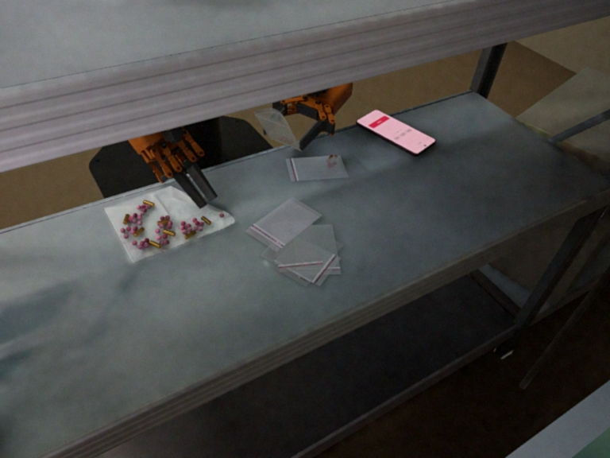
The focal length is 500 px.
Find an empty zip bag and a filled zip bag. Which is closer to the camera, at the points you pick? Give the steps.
Empty zip bag: at (291, 221), depth ≈ 82.5 cm
Filled zip bag: at (314, 167), depth ≈ 93.5 cm
Depths: 82.5 < 93.5
Closer: empty zip bag
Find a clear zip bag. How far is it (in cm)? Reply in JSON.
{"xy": [278, 126], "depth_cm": 83.4}
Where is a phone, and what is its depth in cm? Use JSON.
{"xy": [407, 144], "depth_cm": 100.0}
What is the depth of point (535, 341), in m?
1.47
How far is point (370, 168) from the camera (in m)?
0.95
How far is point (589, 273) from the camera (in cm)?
146.2
